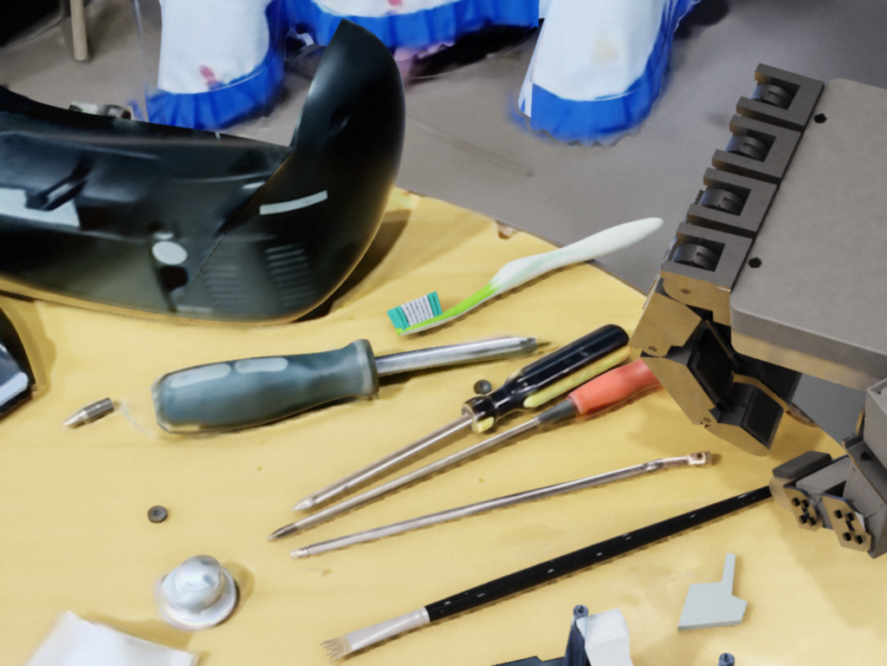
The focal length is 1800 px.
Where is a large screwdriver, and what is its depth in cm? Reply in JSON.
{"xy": [237, 398], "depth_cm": 84.5}
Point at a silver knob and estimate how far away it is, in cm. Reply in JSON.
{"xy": [187, 586], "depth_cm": 77.6}
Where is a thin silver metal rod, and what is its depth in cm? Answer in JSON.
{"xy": [565, 488], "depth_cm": 82.9}
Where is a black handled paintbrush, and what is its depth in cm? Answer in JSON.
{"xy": [611, 551], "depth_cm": 79.9}
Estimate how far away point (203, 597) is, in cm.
77.8
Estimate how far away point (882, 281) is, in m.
0.705
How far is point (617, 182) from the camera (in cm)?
221.8
